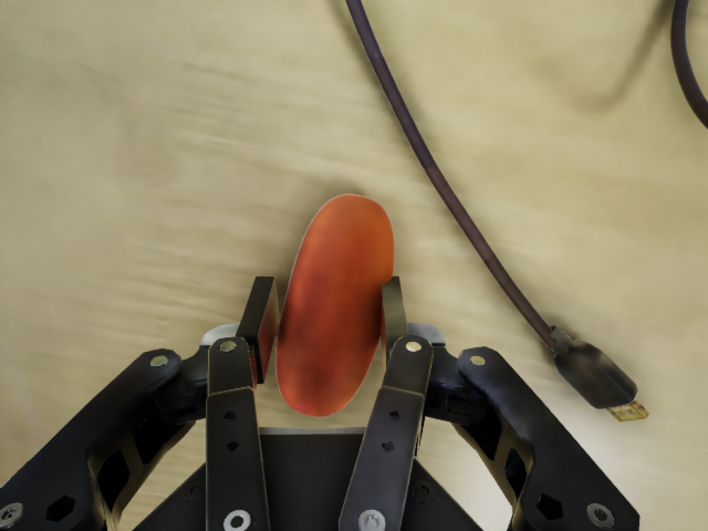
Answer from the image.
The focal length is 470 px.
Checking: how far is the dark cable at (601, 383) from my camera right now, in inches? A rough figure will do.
7 inches
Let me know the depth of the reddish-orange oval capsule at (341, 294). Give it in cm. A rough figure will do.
17 centimeters
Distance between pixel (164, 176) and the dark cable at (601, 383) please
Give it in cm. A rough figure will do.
19 centimeters
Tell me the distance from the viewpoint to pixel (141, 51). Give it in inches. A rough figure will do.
7 inches
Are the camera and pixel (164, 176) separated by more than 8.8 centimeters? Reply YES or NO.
YES
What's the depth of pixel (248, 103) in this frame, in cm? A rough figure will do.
19 centimeters
